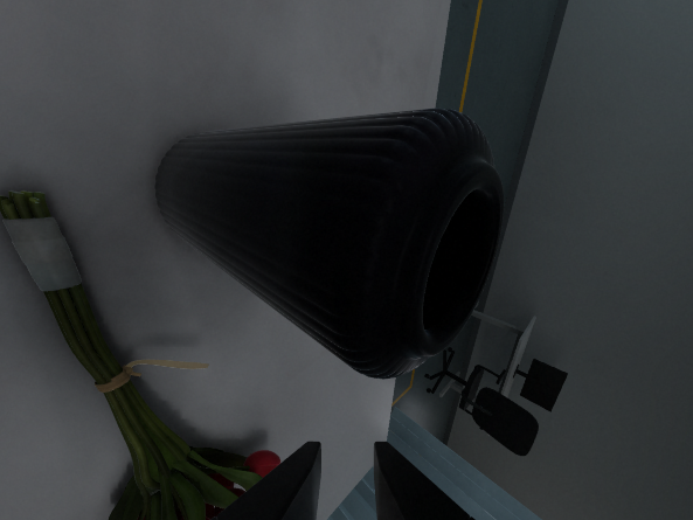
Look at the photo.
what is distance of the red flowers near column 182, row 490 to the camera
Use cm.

It's 20.5cm away.

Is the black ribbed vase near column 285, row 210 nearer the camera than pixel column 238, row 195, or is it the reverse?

It's the black ribbed vase near column 285, row 210.

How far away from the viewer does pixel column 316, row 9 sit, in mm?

That's 228mm.

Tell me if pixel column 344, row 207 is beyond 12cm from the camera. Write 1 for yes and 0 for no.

0

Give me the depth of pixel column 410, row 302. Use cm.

Around 6.5cm.

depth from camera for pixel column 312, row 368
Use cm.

I'd estimate 35.6cm.

